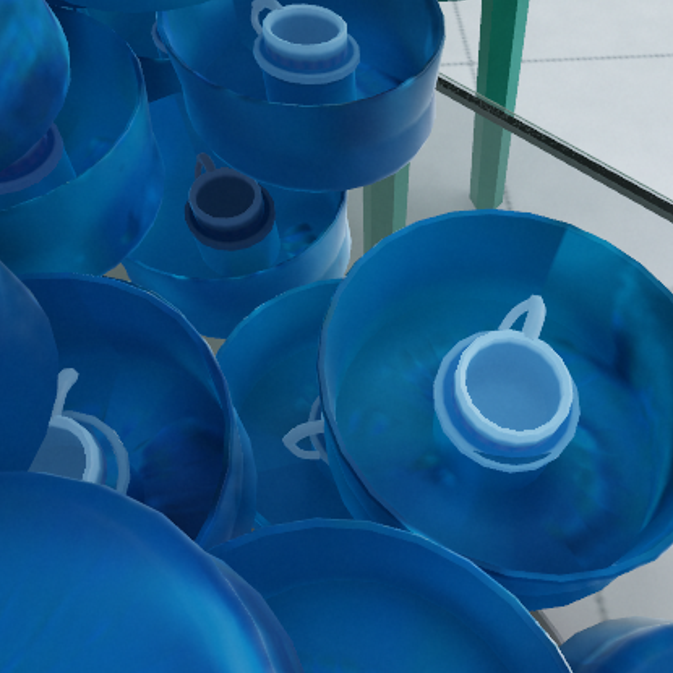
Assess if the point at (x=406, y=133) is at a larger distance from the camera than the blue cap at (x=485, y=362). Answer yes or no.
Yes
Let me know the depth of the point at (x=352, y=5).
15.6 cm
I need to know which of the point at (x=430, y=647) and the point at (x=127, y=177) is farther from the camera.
The point at (x=127, y=177)
